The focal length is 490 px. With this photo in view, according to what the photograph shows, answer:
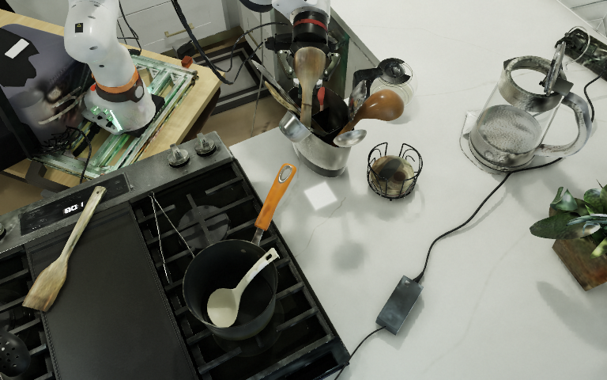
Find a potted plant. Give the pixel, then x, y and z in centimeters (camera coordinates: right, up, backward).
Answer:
(570, 229), at (49.8, -7.3, -92.0)

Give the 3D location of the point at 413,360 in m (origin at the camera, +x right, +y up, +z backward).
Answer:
(0.213, -0.329, -0.950)

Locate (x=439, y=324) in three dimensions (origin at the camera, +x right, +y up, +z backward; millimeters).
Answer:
(274, -269, -988)

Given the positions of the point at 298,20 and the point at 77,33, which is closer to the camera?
the point at 298,20

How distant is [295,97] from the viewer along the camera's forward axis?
1189 mm

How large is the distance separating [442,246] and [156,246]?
0.629 meters

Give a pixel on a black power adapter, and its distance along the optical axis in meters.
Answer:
[398,298], 0.984 meters

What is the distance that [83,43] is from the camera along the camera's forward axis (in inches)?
44.35

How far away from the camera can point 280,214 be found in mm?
1130

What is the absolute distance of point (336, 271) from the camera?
1.052m

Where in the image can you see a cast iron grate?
(179, 313)

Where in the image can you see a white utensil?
[228, 307]

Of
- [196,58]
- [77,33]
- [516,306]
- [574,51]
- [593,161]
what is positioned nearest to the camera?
[516,306]

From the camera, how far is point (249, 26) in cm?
249.3

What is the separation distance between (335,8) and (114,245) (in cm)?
97.6

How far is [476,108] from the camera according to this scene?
1302mm

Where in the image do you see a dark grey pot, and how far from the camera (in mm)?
(224, 263), 988 mm

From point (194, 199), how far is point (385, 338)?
0.544 metres

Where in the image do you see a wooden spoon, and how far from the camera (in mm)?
(312, 64), 939 mm

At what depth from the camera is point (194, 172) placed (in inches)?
45.56

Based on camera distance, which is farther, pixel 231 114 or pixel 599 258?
pixel 231 114

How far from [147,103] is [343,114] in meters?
0.640

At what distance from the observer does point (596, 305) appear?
100.6 cm
